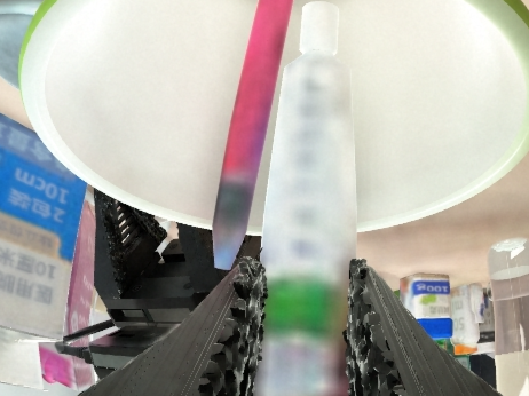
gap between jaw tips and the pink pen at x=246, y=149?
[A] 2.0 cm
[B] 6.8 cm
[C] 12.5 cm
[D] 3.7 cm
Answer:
D
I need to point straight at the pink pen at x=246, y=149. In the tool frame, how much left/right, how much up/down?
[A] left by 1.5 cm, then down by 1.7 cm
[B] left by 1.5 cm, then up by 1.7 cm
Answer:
B
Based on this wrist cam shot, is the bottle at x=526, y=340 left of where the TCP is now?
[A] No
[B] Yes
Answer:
A
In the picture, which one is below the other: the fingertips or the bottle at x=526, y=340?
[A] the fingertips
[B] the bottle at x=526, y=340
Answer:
B
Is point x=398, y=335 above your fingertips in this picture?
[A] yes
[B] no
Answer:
B
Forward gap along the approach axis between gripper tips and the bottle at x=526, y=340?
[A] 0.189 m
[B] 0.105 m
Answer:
A
